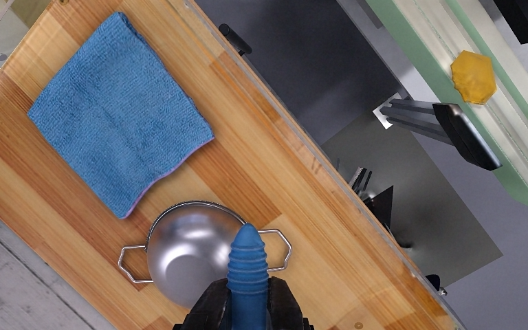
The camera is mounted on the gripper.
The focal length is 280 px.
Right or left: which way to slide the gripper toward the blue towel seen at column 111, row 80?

left

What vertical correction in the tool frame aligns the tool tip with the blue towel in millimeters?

up by 126 millimeters

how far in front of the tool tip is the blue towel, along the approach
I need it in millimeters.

approximately 51 millimeters

